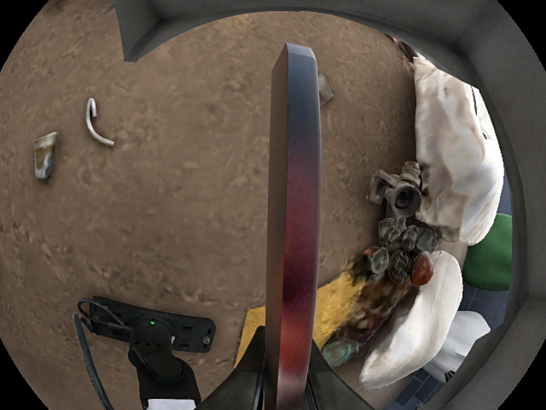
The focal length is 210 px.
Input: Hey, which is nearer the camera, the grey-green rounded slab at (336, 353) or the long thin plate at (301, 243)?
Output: the long thin plate
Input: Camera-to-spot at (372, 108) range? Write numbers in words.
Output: thirty-eight centimetres
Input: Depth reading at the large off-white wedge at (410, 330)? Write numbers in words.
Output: thirty-four centimetres
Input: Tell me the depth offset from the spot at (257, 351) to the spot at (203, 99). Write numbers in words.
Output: eighteen centimetres
